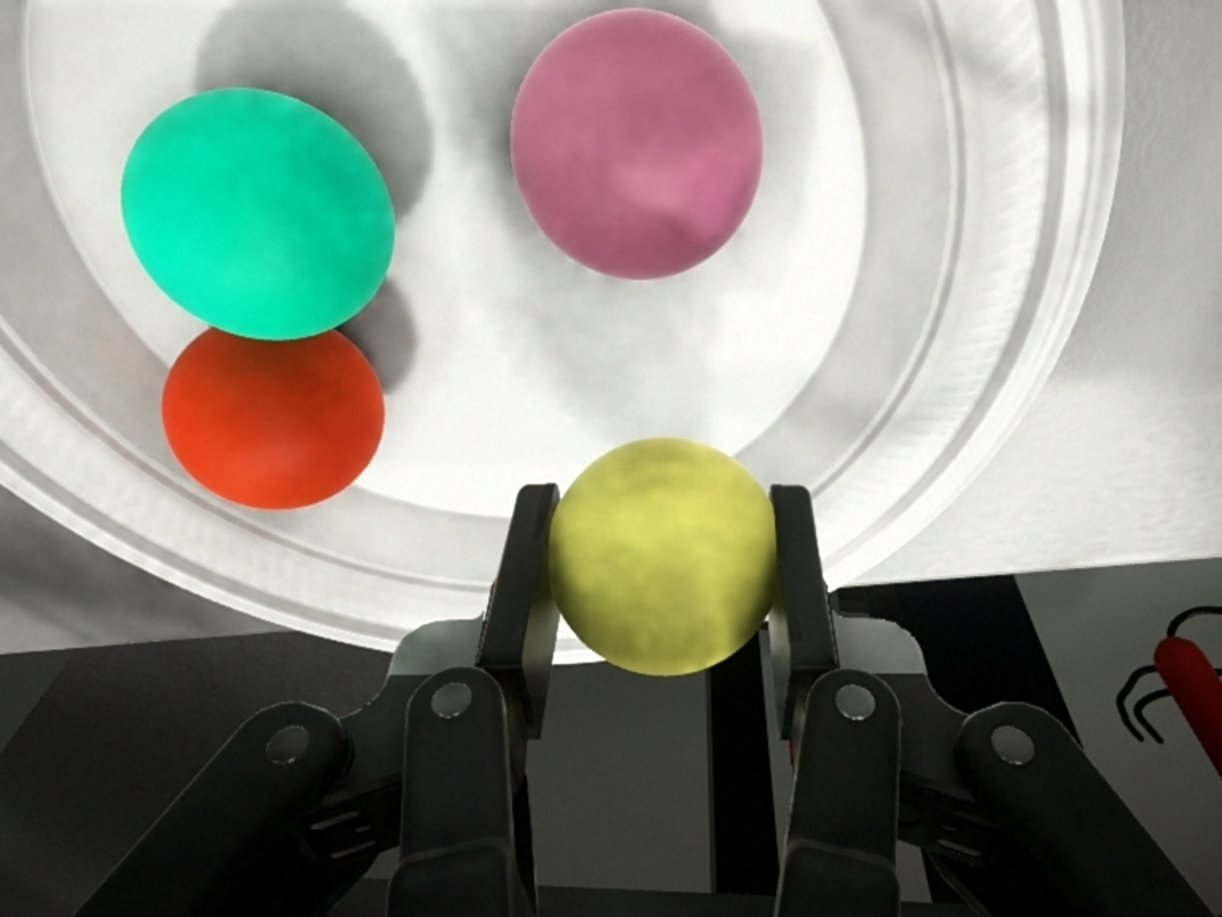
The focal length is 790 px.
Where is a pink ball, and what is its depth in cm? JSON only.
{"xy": [635, 196], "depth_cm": 11.1}
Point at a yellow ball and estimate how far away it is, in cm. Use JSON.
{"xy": [673, 565], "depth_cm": 11.5}
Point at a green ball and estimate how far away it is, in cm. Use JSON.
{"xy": [261, 198], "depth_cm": 11.6}
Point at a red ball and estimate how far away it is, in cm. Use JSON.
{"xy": [264, 398], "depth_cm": 14.2}
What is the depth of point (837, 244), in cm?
15.8
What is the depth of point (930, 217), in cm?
14.4
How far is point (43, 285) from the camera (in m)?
0.155
